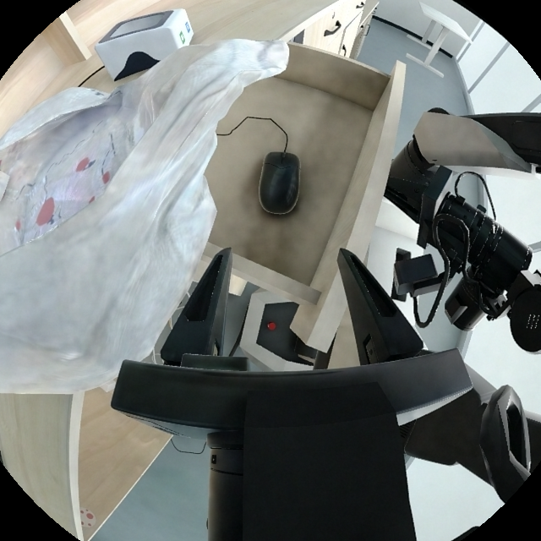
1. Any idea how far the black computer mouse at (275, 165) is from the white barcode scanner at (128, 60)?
10.1 inches
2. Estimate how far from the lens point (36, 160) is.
5.9 inches
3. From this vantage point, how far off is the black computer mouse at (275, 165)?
10.7 inches
